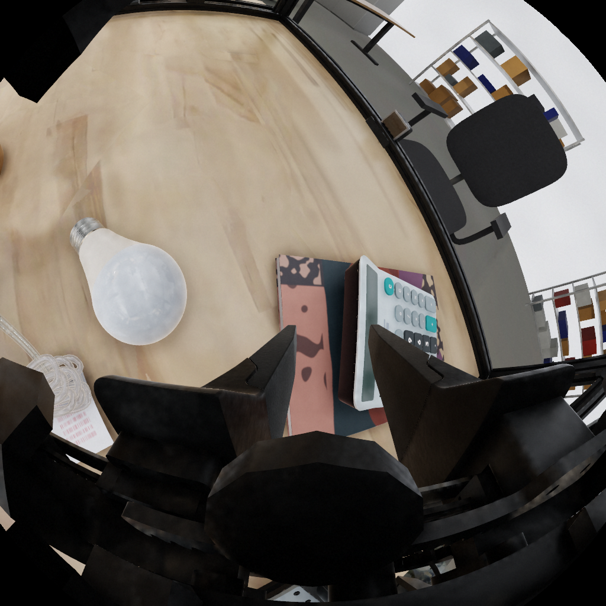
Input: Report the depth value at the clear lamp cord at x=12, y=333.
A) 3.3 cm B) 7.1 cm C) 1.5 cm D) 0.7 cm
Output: B)
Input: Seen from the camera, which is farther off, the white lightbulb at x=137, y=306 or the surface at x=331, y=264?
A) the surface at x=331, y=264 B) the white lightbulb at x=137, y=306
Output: A)
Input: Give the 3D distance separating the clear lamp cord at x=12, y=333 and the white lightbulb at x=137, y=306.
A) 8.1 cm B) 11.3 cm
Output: A)
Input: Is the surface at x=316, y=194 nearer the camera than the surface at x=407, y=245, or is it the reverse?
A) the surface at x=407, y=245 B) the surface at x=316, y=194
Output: B)
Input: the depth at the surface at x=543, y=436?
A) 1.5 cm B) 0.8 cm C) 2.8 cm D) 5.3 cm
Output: C)
